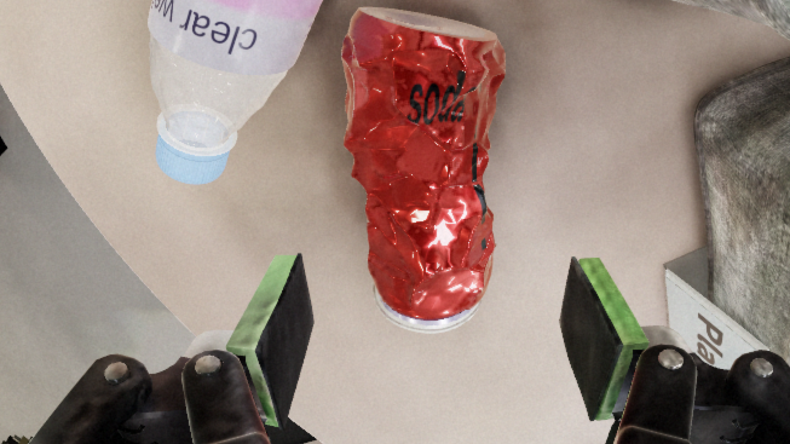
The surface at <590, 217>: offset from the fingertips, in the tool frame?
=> Right by 3.0in, then down by 0.9in, then forward by 3.3in.
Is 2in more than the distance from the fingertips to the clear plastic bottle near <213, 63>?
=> No.
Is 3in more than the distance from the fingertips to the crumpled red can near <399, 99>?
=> Yes.
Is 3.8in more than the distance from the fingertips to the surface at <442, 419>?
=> No.
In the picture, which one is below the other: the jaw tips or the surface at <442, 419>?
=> The surface at <442, 419>.
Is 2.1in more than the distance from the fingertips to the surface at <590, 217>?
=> No.
